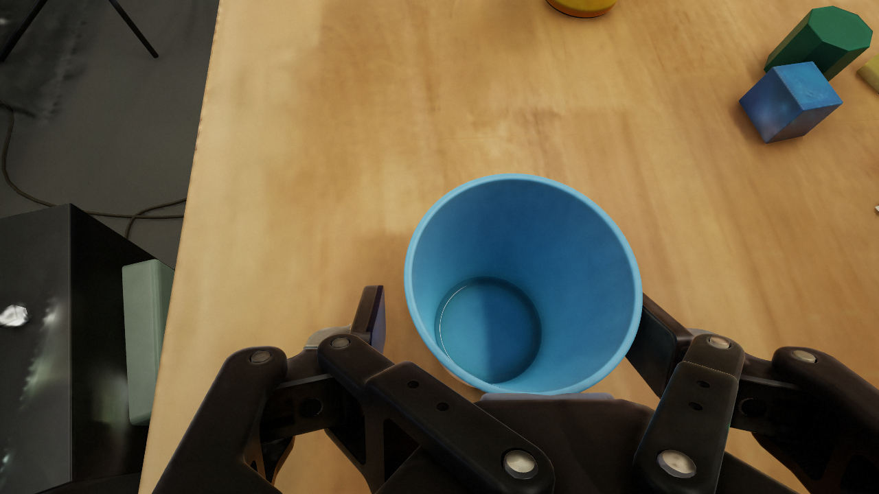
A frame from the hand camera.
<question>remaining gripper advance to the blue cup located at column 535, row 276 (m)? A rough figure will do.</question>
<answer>0.03 meters.</answer>
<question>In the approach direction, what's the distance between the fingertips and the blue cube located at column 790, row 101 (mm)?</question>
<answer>104 millimeters.</answer>
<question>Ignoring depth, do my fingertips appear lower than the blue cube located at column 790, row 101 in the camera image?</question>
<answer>Yes.</answer>
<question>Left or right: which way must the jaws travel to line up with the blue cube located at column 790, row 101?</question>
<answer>Right.</answer>
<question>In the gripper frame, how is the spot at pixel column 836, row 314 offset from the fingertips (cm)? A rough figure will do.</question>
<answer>It's 19 centimeters right, 4 centimeters down and 4 centimeters forward in the gripper's frame.</answer>
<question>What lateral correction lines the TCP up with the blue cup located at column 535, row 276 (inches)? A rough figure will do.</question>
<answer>1 inch right.</answer>
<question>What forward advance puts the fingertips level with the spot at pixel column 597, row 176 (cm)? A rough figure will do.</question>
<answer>10 centimeters.</answer>
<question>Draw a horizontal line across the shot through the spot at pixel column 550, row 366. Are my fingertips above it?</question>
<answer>Yes.</answer>
